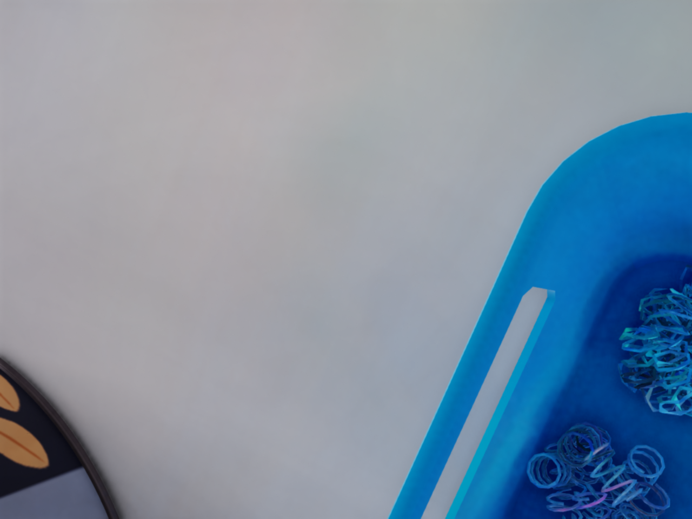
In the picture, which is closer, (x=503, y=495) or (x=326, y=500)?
(x=503, y=495)

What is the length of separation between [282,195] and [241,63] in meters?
0.036

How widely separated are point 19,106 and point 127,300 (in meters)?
0.064

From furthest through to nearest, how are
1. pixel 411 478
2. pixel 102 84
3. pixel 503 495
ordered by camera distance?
1. pixel 102 84
2. pixel 503 495
3. pixel 411 478

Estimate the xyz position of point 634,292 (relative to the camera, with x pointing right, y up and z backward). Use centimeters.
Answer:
(6.3, -0.7, -17.1)

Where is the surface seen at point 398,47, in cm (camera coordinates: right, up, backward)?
(1.3, 5.1, -18.8)

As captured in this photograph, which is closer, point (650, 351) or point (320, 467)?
point (650, 351)

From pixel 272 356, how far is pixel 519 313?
0.204ft

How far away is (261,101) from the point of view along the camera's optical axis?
19.9 centimetres

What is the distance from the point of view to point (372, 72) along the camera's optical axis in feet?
0.624

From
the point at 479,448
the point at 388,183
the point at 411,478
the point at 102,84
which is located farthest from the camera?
the point at 102,84

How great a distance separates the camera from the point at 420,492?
118 mm

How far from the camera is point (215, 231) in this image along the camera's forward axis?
0.203 m

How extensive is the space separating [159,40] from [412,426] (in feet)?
0.391

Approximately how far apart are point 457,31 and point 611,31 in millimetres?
34

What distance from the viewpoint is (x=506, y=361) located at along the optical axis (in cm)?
18.1

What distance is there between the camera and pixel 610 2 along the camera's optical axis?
0.174m

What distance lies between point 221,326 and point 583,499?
3.82 inches

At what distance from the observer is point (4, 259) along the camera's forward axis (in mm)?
223

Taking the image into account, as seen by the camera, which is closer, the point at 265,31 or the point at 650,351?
the point at 650,351

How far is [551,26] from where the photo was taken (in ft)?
0.583

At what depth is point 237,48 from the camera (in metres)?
0.201

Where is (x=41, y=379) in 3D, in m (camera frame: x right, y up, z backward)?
(-0.085, -0.033, -0.219)
